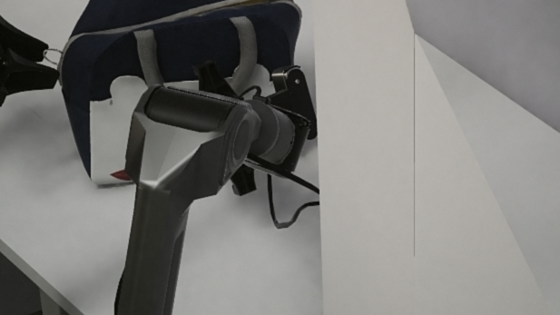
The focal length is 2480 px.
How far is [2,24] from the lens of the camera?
2.653 meters

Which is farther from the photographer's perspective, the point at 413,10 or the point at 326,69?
the point at 413,10

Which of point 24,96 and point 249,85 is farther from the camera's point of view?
point 24,96

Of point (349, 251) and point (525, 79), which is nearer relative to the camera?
point (349, 251)

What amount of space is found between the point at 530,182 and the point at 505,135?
84mm

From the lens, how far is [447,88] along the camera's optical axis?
283.3 cm

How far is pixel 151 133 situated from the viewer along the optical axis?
218.7 cm

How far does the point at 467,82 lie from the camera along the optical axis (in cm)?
284.1

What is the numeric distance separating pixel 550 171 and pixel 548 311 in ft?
5.726

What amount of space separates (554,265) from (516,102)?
0.280 m

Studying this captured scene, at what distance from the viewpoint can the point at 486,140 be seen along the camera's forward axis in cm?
276.1

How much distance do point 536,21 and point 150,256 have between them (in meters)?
0.718

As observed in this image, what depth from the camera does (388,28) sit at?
3.982 feet

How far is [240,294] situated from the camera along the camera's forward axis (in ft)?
8.485

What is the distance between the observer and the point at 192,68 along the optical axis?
8.700 feet

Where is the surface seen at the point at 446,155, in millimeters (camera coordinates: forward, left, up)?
(1105, -74, 1)

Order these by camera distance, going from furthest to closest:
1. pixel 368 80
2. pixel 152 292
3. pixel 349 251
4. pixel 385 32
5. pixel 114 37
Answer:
pixel 114 37 > pixel 152 292 > pixel 349 251 > pixel 368 80 > pixel 385 32

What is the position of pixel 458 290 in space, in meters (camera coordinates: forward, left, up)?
(1.130, -0.082, -0.060)

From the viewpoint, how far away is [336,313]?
1.682 metres

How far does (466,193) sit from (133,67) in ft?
5.207

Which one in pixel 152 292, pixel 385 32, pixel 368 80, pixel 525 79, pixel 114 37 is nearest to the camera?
pixel 385 32

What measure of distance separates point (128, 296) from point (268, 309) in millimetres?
403

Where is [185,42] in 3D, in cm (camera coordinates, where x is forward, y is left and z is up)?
(262.9, 10.0, 12.2)
